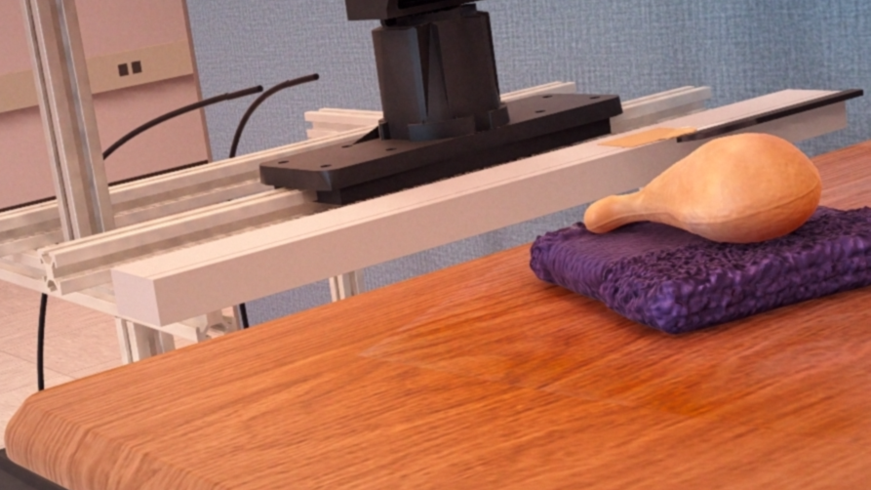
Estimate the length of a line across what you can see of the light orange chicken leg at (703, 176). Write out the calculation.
Real size ≈ 3.2 cm
Endpoints: (703, 144), (703, 237)
Apparent size = 237 - 144 = 93 px
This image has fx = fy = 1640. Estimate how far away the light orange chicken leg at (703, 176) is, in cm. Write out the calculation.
Depth = focal length · real size / apparent size = 1640 · 3.2 / 93 = 56.4 cm
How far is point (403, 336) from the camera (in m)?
0.557
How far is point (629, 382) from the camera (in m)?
0.472
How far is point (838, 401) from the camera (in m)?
0.431
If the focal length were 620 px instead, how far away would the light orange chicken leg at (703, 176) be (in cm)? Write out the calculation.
Depth = focal length · real size / apparent size = 620 · 3.2 / 93 = 21.3 cm
